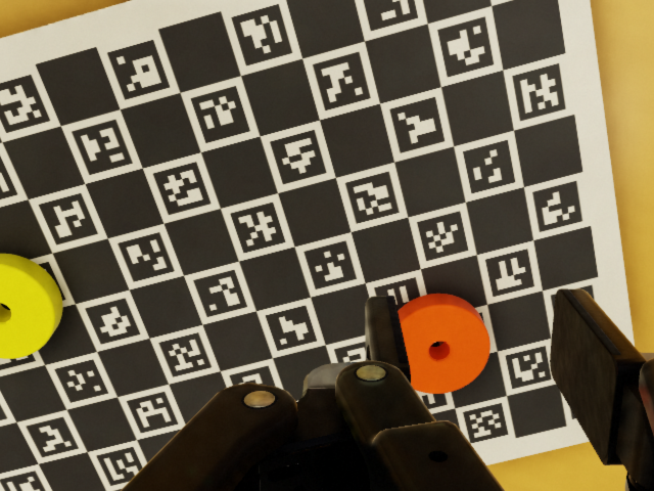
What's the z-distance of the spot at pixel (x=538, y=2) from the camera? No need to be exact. 23 centimeters
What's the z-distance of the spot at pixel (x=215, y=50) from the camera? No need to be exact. 23 centimeters
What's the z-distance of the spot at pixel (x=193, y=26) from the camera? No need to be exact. 23 centimeters
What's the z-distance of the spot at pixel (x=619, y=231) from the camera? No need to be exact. 25 centimeters
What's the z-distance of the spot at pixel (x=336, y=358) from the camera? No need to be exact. 27 centimeters
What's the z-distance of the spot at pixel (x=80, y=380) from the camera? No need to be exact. 27 centimeters
